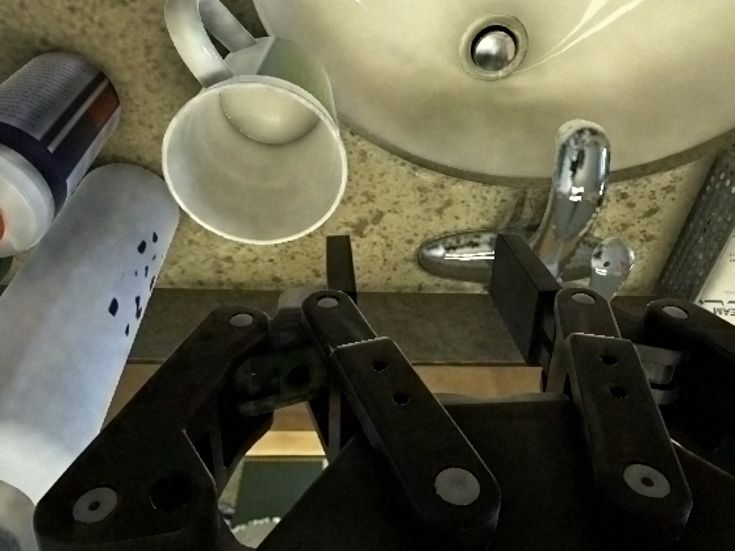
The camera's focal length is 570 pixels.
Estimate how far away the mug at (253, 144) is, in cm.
33.6
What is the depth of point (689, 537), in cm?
7.7
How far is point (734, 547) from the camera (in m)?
0.08
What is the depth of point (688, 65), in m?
0.47
